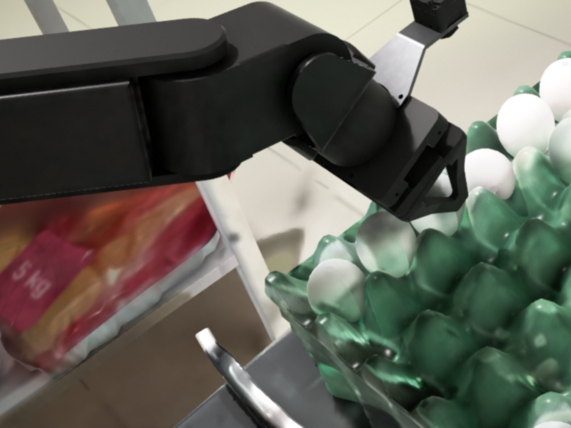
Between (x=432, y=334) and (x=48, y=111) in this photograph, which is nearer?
(x=48, y=111)

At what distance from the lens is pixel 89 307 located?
1457 mm

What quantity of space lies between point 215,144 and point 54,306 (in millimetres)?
1039

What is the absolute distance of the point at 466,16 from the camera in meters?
0.60

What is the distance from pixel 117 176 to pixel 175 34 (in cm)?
8.1

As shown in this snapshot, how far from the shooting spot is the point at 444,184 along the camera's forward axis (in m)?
0.67

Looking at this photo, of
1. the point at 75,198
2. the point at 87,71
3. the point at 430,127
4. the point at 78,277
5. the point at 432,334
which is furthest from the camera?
the point at 75,198

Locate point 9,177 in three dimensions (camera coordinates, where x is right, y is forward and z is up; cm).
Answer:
(-14.4, 50.5, 1.9)

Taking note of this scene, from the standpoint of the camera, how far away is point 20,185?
19.99 inches

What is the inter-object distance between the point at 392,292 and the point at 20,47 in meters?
0.29

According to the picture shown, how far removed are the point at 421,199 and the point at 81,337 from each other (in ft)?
3.12

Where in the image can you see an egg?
(326, 284)

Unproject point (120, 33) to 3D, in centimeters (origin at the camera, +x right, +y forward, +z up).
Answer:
(-8.6, 50.3, 9.5)

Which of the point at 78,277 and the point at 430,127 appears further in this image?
the point at 78,277

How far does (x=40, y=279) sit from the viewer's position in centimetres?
152.2

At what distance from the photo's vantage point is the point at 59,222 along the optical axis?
1602mm

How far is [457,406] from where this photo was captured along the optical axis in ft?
1.88

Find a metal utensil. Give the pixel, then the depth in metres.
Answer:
[224, 365], 0.719 metres

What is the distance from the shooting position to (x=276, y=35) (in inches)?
20.09
